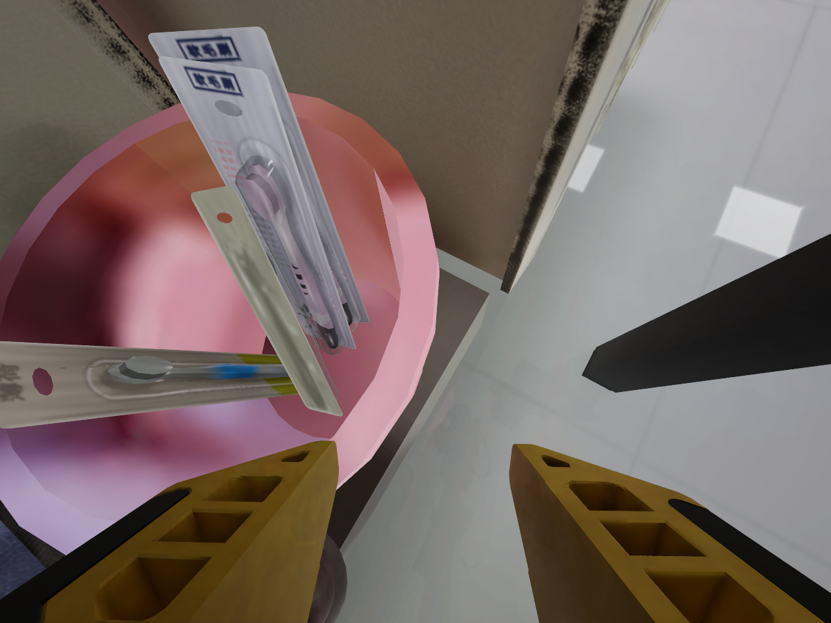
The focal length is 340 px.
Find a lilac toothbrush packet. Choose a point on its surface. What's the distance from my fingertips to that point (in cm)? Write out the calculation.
Where the fingertips would meet: pixel (421, 457), depth ~ 9.3 cm
Lilac toothbrush packet: pixel (295, 234), depth ~ 19.8 cm
Ahead = object depth - fingertip depth = 19.8 - 9.3 = 10.5 cm
Right of the fingertips ~ -7.3 cm
Down from the fingertips ~ -8.6 cm
Distance = sqrt(ahead**2 + right**2 + down**2) = sqrt(10.5**2 + (-7.3)**2 + (-8.6)**2) = 15.4 cm
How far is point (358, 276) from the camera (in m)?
0.343
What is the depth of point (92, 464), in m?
0.152
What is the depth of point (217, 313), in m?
0.281
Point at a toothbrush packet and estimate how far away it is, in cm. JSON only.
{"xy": [78, 379], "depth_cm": 17.0}
